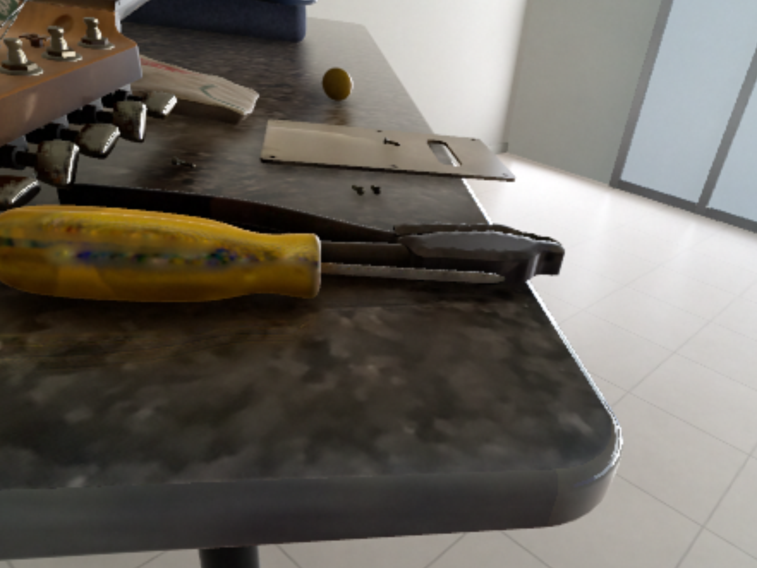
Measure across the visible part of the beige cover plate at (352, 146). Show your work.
Physical size ≈ 13.8 cm
Edges: (264, 141), (499, 159)
Apparent size = √((499 − 264)² + (159 − 141)²) = 236 px
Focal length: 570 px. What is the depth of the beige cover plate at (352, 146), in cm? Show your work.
Distance = focal length × physical size / apparent size = 570 × 13.8 / 236 = 33.3 cm
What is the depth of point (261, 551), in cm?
98.6
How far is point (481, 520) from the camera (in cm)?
13.2
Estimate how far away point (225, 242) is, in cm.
16.2
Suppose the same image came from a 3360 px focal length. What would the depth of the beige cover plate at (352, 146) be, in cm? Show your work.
Distance = focal length × physical size / apparent size = 3360 × 13.8 / 236 = 196.5 cm
